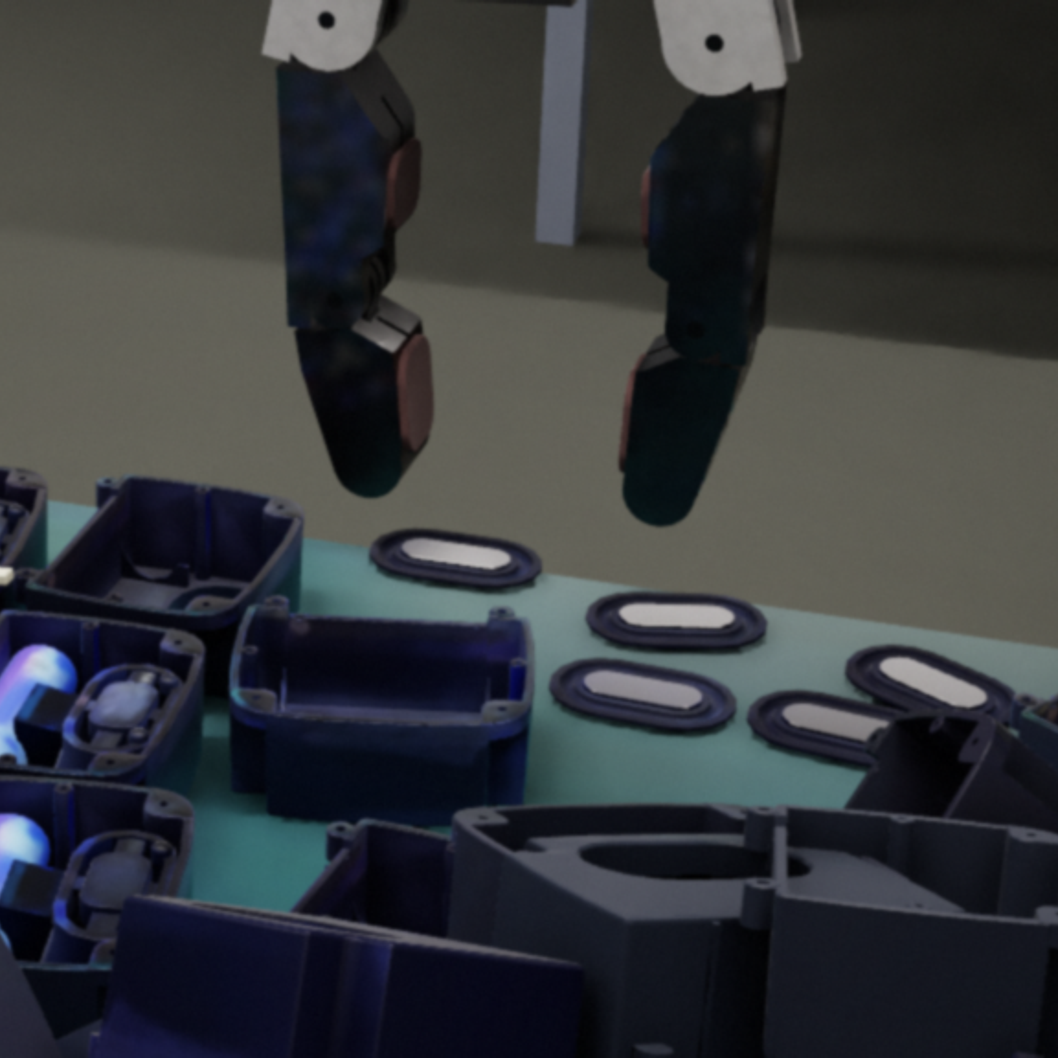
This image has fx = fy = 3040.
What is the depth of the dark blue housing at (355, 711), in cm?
75.5
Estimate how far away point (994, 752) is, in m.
0.612
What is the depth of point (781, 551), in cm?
254.8
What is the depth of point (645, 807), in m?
0.621
